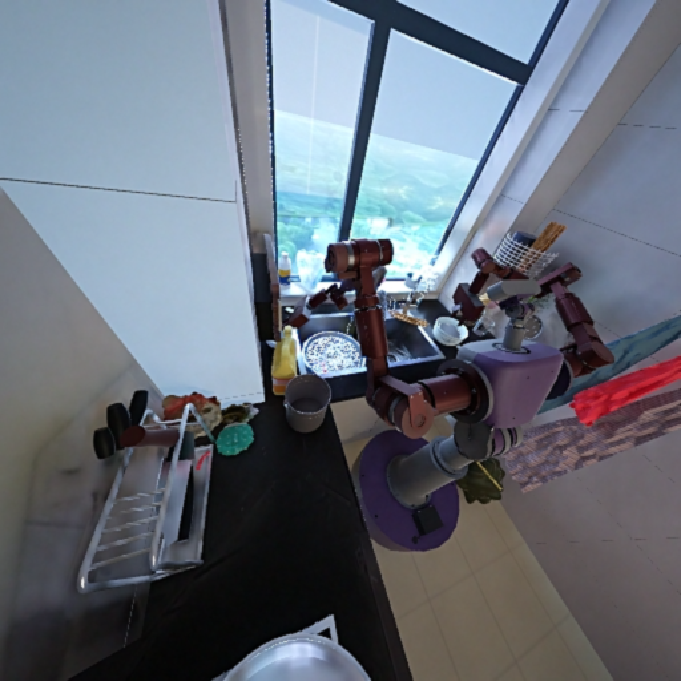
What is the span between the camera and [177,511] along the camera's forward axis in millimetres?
478

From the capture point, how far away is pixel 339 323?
1.307 metres

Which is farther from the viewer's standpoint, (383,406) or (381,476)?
(381,476)

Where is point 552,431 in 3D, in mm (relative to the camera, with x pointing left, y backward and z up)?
(-963, -987, -414)

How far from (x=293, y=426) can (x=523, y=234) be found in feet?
4.388

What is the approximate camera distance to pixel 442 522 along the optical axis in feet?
3.548

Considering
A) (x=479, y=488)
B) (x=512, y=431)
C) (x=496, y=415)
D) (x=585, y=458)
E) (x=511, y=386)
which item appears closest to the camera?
(x=511, y=386)

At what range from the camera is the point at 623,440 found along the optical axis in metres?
0.834

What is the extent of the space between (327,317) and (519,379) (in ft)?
2.945

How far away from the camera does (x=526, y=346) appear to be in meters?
0.641

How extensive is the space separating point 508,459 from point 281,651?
3.888 ft

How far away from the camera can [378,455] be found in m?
1.247

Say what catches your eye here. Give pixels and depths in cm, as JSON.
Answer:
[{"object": "yellow soap bottle", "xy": [282, 362], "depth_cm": 71.1}, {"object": "brown chopping board", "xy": [275, 311], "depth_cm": 70.3}, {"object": "patterned cloth", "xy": [564, 444], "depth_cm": 95.7}, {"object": "round silver pan", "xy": [291, 636], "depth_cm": 39.0}, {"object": "red cloth", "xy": [584, 407], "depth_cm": 88.4}, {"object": "grey cylindrical container", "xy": [309, 410], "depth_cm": 82.7}]

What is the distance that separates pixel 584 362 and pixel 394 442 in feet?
3.083

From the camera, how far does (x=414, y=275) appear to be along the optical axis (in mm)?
1419

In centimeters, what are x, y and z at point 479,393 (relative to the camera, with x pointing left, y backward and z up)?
(-34.6, -54.2, -13.1)

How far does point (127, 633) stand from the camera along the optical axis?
401 millimetres

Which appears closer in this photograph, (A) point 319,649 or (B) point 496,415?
(A) point 319,649
